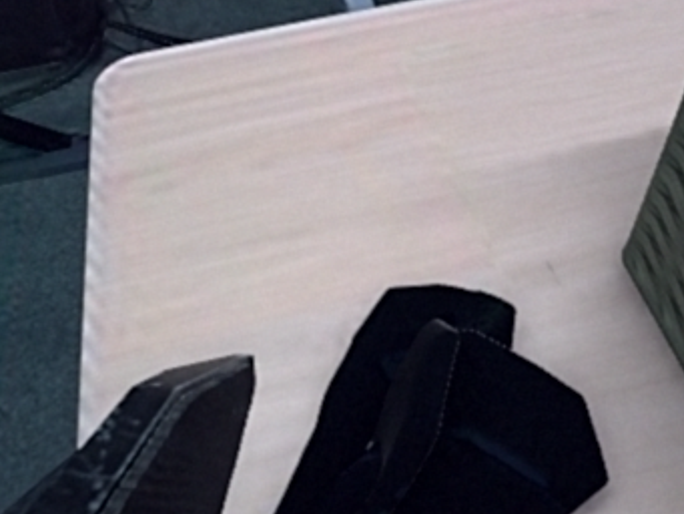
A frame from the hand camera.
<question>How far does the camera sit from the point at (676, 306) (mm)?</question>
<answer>211</answer>
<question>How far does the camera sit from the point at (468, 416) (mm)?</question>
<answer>204</answer>
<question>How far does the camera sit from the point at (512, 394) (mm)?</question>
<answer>205</answer>
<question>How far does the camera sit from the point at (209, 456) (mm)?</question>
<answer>85</answer>
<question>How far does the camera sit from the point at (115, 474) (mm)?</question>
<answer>64</answer>
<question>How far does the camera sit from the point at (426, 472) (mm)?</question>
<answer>186</answer>
